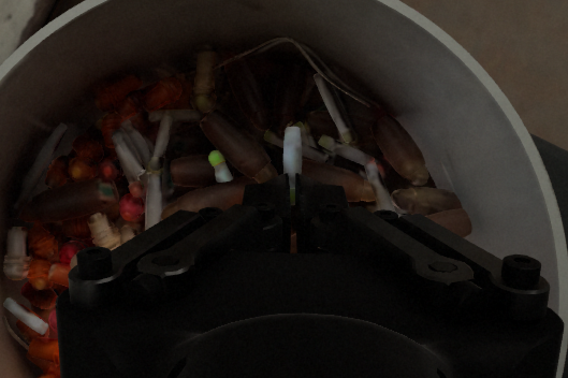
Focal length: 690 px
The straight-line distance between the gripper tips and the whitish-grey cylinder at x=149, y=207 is 6 centimetres.
